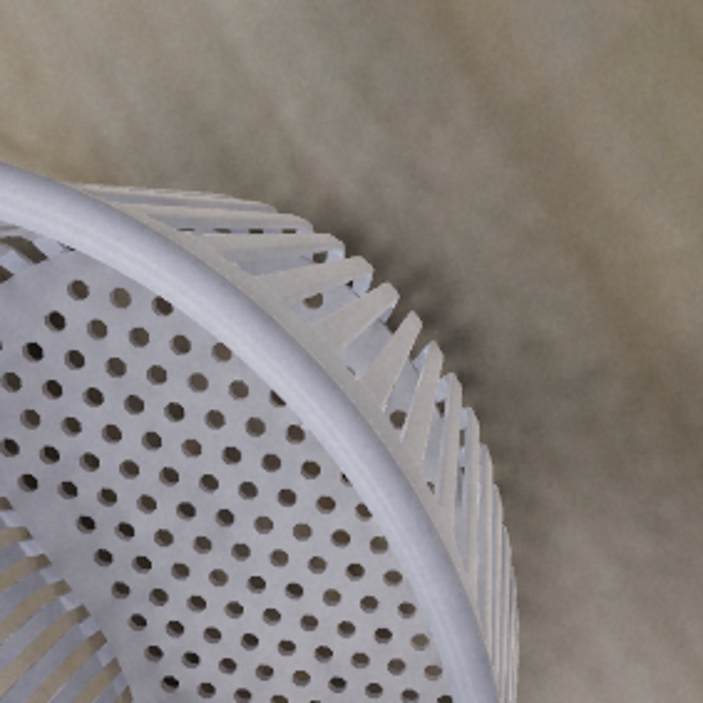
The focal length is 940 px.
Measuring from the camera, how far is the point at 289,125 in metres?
0.16

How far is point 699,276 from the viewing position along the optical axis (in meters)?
0.15

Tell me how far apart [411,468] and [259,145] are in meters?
0.09

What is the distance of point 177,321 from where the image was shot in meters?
0.17

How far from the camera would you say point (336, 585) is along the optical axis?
0.567 ft

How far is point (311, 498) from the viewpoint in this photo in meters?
0.17

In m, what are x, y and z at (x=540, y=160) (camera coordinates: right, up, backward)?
(0.031, 0.031, -0.153)

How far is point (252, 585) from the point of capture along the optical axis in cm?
17.9

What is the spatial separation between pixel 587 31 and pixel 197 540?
112 millimetres

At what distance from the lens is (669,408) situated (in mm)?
158

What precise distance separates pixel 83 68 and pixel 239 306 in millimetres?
107

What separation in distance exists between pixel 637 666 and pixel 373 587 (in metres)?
0.05

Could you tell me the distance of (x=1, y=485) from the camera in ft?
0.59

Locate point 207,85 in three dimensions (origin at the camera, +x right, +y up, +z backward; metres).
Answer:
(-0.022, 0.041, -0.160)

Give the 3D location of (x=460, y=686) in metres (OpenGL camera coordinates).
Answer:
(0.009, -0.027, -0.072)

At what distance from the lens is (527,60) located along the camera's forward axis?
0.15 metres

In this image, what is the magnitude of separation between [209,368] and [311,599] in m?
0.05
